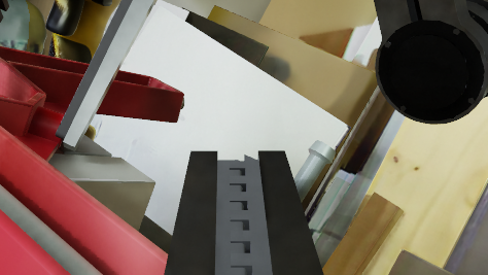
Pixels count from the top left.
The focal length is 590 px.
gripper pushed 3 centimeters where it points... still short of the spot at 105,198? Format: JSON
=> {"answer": true}
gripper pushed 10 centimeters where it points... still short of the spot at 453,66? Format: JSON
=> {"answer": true}
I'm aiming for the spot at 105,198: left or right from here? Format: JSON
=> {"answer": "left"}
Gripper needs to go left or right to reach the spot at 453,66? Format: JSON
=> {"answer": "right"}
